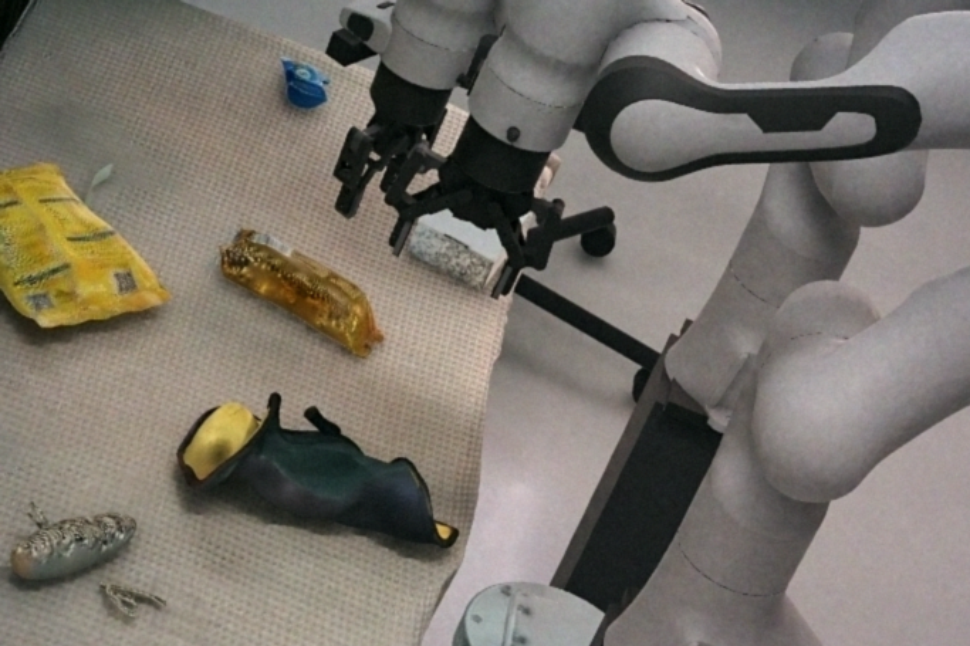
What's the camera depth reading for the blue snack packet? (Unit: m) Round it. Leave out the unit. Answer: 3.3
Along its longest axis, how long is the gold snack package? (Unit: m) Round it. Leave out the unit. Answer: 0.2
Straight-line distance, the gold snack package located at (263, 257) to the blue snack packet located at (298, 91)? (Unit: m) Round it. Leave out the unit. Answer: 0.4
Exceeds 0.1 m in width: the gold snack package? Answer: No.
